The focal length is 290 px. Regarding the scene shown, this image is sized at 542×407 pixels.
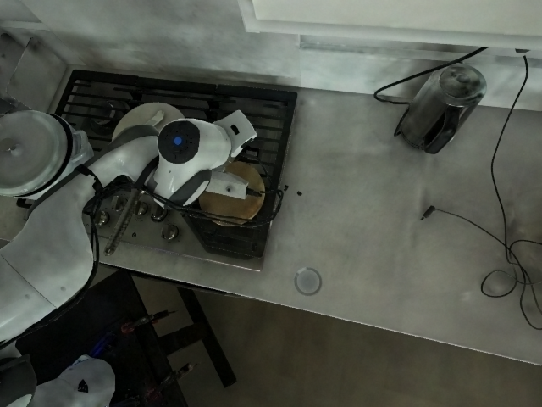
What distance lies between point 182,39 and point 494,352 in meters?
1.086

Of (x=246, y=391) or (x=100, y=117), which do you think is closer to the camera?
(x=100, y=117)

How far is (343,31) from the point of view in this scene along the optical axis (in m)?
0.338

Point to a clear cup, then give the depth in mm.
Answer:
(307,283), 745 mm

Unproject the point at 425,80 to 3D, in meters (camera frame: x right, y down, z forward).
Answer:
(0.400, -0.319, 0.761)

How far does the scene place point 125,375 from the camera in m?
0.927

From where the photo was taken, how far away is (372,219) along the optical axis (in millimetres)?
767

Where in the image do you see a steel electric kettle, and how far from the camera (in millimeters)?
[441, 100], 628 millimeters

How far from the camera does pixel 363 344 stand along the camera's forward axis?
1532mm

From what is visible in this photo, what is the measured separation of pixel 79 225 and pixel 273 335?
1.380 m

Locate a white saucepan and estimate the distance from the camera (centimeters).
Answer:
[125,219], 68.2 centimeters

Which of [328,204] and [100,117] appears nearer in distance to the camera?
[328,204]

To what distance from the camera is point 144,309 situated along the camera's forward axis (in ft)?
3.256

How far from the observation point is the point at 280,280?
0.758m

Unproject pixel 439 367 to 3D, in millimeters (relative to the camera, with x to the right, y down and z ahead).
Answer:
(835, 814, 1462)

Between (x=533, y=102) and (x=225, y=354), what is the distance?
165.8cm

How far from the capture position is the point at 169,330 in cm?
168.2

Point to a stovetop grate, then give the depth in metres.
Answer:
[191,87], 0.893 metres

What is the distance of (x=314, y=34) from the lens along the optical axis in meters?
0.350

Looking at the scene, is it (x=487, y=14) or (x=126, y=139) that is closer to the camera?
(x=487, y=14)

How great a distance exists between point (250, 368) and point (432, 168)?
4.489 feet
